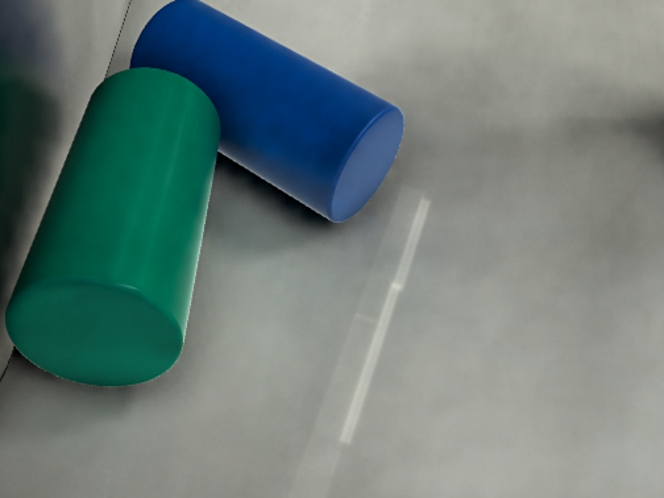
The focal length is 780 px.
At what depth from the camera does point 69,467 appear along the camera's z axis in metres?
0.13

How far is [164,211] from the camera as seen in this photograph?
136mm

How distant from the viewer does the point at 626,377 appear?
16.3 cm

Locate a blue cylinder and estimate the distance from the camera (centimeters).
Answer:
[287,98], 16.6 centimeters

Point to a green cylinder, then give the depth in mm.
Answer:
(65, 312), 125 mm

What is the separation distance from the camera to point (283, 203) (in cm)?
18.3

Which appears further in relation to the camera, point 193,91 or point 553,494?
point 193,91

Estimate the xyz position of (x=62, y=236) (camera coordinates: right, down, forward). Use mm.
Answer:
(-44, -2, 127)

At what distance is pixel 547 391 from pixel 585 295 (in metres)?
0.03

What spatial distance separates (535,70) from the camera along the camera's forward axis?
0.24 metres

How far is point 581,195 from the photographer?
0.20 m

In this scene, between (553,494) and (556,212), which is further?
(556,212)

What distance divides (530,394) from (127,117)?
0.10 m

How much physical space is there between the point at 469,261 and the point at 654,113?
99 mm

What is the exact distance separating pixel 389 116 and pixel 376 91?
0.06m

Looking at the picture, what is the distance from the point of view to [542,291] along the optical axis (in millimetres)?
176

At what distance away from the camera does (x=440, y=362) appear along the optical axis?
0.517 feet

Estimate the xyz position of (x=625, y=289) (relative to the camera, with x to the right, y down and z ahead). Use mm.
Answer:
(68, 9, 182)

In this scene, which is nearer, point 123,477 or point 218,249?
point 123,477
